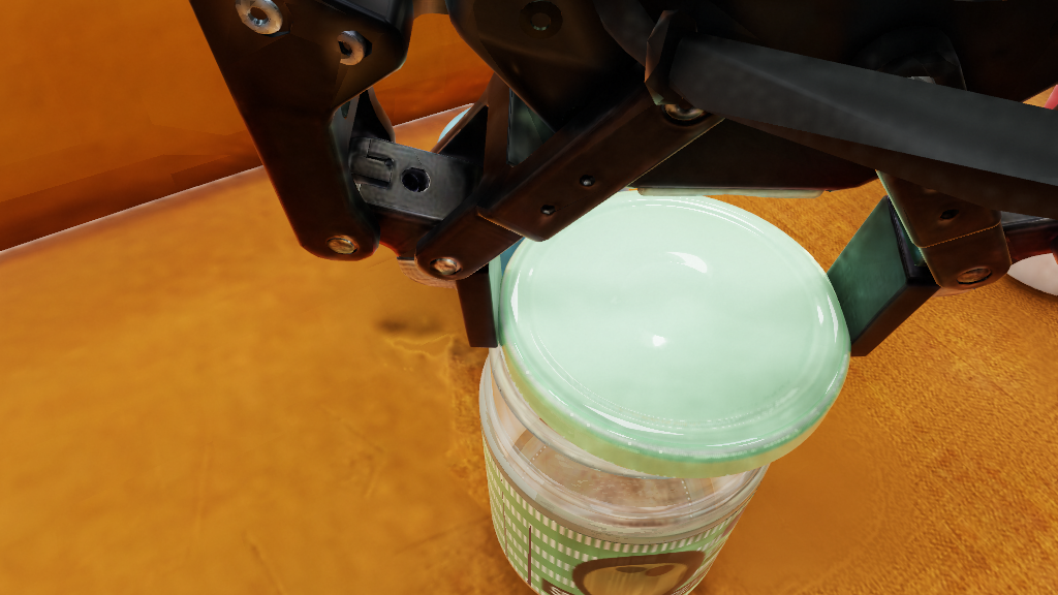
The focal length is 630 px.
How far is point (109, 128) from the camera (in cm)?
35.4
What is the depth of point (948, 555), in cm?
23.6
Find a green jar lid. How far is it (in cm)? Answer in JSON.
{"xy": [701, 352], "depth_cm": 14.5}
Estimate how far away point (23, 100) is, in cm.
32.9
